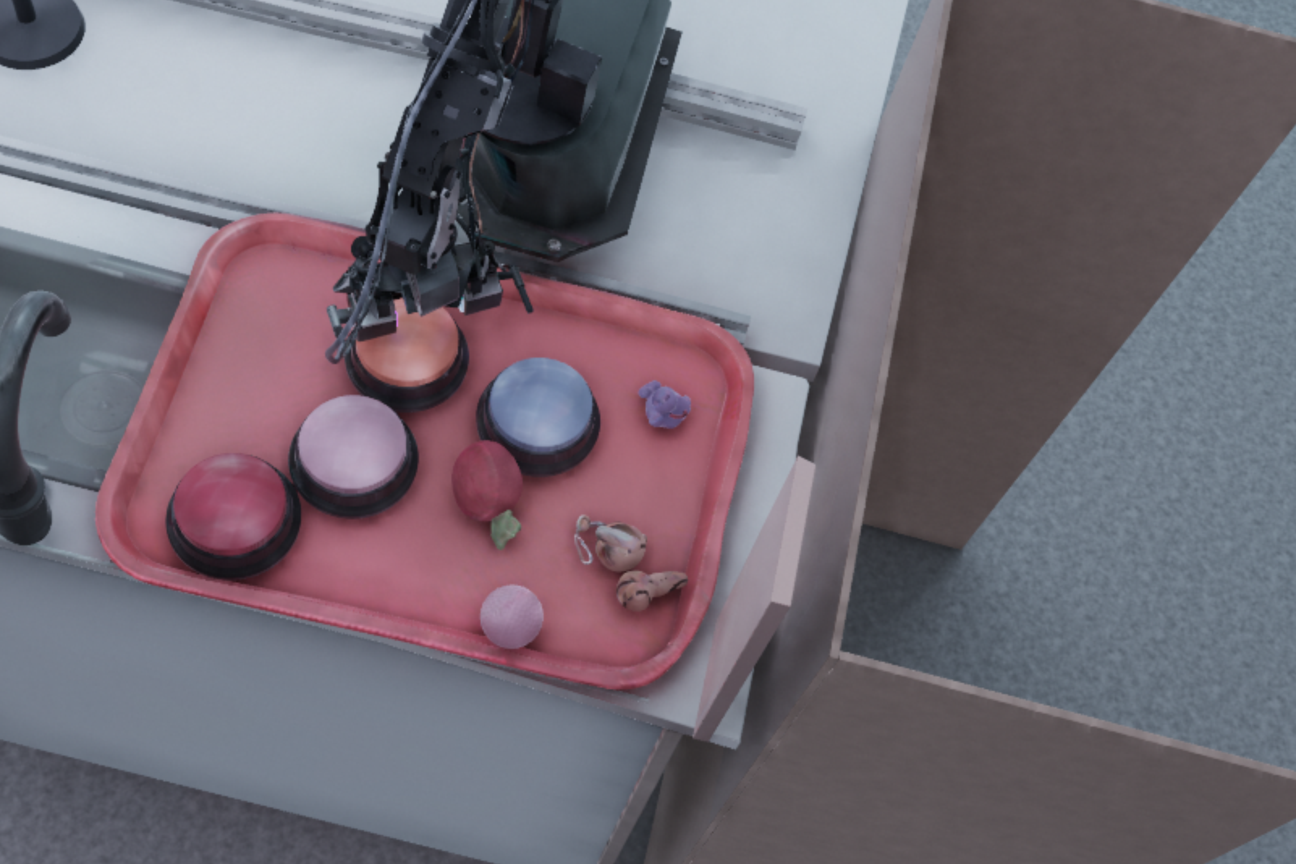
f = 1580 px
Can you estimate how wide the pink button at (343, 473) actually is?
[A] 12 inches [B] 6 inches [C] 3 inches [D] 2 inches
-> [C]
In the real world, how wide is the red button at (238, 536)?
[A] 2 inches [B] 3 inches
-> [B]
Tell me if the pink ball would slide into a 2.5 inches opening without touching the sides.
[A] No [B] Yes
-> [B]
